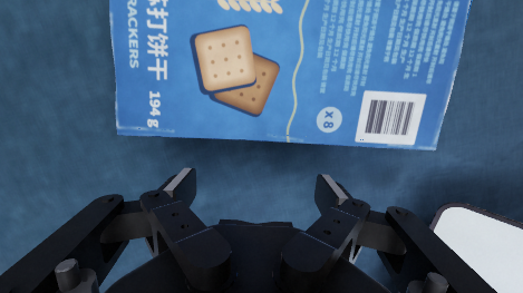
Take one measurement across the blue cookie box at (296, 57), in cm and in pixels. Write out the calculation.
Real size ≈ 21.2 cm
Opposite edges: (112, 48), (458, 65)
Apparent size = √((458 - 112)² + (65 - 48)²) = 346 px
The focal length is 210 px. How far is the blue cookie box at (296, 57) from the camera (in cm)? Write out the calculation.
Depth = focal length × real size / apparent size = 210 × 21.2 / 346 = 12.9 cm
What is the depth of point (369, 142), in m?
0.14
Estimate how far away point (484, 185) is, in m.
0.20
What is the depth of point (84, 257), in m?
0.07
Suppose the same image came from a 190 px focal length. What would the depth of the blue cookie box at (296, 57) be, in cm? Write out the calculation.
Depth = focal length × real size / apparent size = 190 × 21.2 / 346 = 11.6 cm
